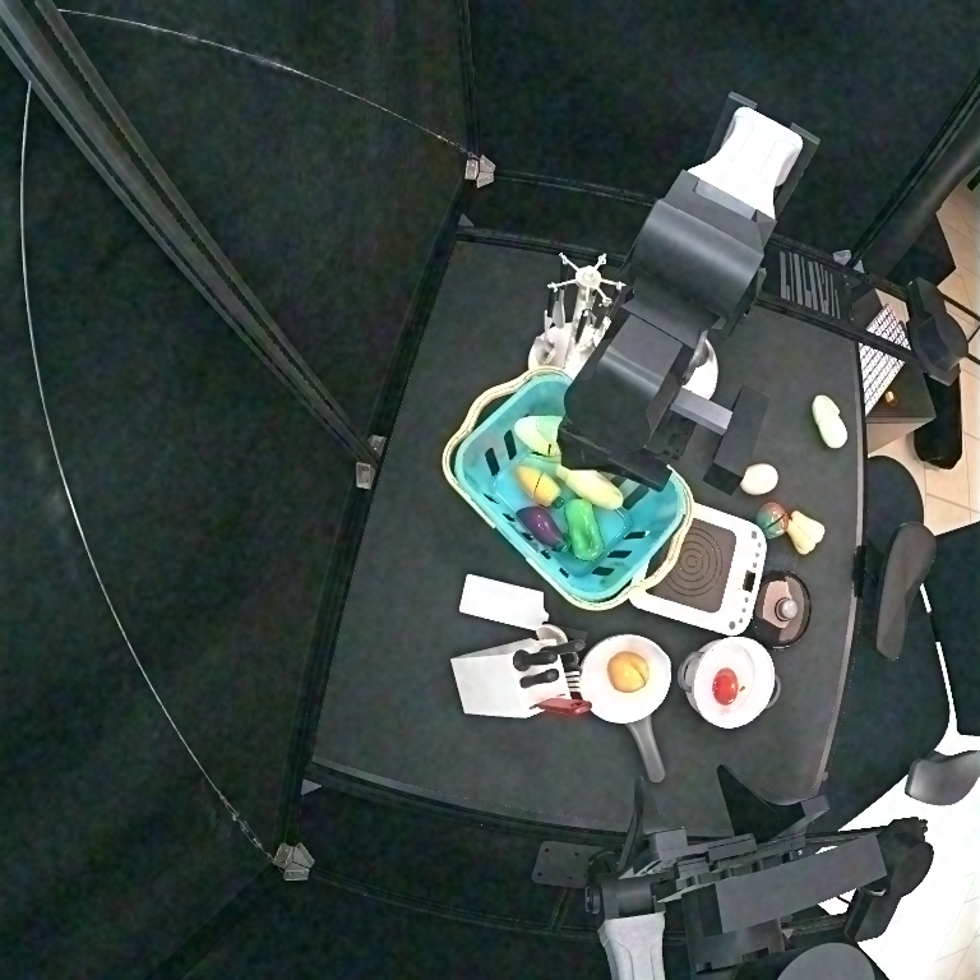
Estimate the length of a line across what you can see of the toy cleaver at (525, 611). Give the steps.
Real size ≈ 5.0 cm
Edges: (521, 627), (531, 589)
Size in the image = √((531 - 521)² + (627 - 589)²) = 39 px
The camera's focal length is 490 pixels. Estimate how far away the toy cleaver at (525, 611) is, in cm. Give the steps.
Distance from the camera = focal length · real size / size in the image = 490 · 5.0 / 39 = 62.8 cm
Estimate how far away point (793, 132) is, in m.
0.287
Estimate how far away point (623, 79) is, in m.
0.550
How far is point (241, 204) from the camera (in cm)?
27.3
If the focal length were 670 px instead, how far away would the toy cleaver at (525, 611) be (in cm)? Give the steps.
Distance from the camera = focal length · real size / size in the image = 670 · 5.0 / 39 = 85.9 cm
